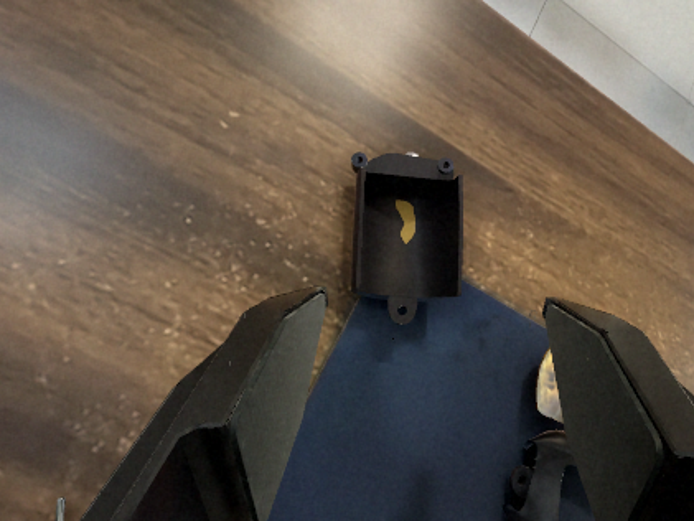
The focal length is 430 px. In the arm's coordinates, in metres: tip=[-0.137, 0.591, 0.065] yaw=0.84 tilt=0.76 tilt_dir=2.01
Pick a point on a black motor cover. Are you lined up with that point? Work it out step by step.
Black motor cover: at (391, 253)
Going straight down, the gripper lands at: (395, 306)
Error right in the image ≈ 0.002 m
Error up in the image ≈ 0.020 m
Image right, in the arm's axes = (cos(yaw), sin(yaw)) = (cos(0.84), sin(0.84)) = (0.667, 0.745)
Image up, in the arm's axes = (-sin(yaw), cos(yaw)) = (-0.745, 0.667)
Move = error right · image right + error up · image up = 0.002 · (0.667, 0.745) + 0.020 · (-0.745, 0.667) = (-0.014, 0.015) m
Goal = tip + move = (-0.137, 0.591) + (-0.014, 0.015) = (-0.151, 0.606) m
Length of the move = √((-0.014)² + 0.015²) = 0.021 m
Lined up (within 0.02 m)? 0.021 ≥ 0.02, so no
